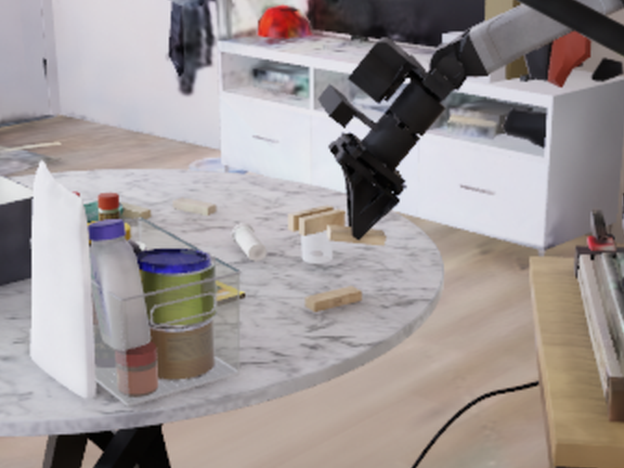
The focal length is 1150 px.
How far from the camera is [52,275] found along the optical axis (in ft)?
4.194

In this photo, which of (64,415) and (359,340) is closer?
(64,415)

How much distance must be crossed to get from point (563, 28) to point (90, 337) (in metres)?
0.665

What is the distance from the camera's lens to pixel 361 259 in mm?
1715

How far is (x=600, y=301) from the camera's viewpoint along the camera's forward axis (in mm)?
1523

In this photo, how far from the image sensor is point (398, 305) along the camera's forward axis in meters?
1.536

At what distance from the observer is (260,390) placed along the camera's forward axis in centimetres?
129.9

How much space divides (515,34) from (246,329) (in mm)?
495

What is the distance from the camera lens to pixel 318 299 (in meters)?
1.517

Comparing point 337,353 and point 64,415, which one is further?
point 337,353

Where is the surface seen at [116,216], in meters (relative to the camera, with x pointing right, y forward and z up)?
(-0.232, 1.378, 0.021)

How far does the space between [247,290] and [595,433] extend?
0.543m

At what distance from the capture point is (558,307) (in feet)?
5.274

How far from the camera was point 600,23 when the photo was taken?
91.5 cm

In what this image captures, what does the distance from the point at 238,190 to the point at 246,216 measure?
159mm

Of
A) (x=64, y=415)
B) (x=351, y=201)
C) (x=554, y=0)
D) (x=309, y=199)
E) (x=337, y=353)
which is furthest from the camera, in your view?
(x=309, y=199)

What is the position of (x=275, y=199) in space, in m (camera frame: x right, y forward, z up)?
(-0.063, 2.016, 0.060)

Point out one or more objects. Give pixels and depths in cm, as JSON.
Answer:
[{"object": "white packet", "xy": [60, 283], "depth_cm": 126.9}, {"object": "clear bin", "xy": [197, 348], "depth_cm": 128.5}, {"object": "blue-lidded container", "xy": [147, 264], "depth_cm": 126.8}]
